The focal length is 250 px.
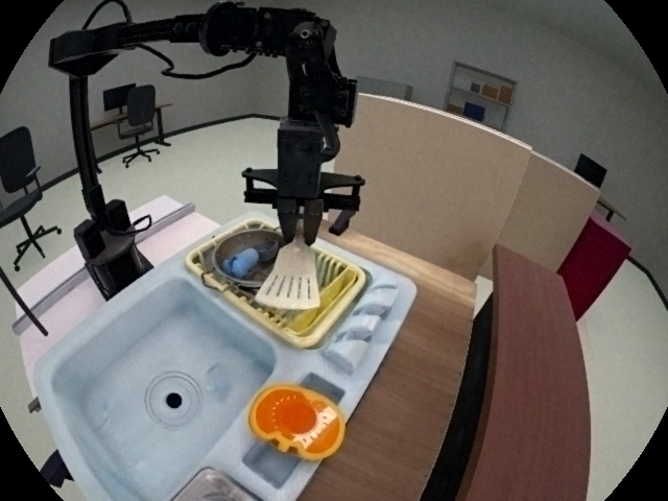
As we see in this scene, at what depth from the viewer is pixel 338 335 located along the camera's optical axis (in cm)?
21.6

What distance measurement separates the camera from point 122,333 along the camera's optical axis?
0.20m

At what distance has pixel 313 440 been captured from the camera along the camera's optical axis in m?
0.13

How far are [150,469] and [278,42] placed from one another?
36.2 cm

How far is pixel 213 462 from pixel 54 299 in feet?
1.67

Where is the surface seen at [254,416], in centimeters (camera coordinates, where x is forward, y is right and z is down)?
(13.2, -5.1, 10.6)

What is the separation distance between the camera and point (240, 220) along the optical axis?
350 millimetres

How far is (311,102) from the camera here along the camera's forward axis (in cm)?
14.3

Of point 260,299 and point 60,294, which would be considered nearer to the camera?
point 260,299

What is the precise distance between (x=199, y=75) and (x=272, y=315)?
0.860 ft

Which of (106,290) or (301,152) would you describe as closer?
(301,152)

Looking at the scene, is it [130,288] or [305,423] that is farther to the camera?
[130,288]

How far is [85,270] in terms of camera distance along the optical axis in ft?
1.13

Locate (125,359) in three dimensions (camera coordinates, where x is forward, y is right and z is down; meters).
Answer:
(0.206, -0.242, 0.127)

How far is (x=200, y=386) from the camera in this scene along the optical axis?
21.2 centimetres

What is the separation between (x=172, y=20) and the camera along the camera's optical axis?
4.41 inches

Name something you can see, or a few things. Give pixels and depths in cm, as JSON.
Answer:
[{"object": "scoop", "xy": [264, 253], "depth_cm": 28.9}, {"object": "spatula", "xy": [301, 267], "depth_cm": 20.4}, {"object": "yellow dish rack", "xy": [310, 319], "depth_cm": 26.5}, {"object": "orange pumpkin", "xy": [313, 422], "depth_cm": 13.6}]

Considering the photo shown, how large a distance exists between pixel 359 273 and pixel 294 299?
137 millimetres
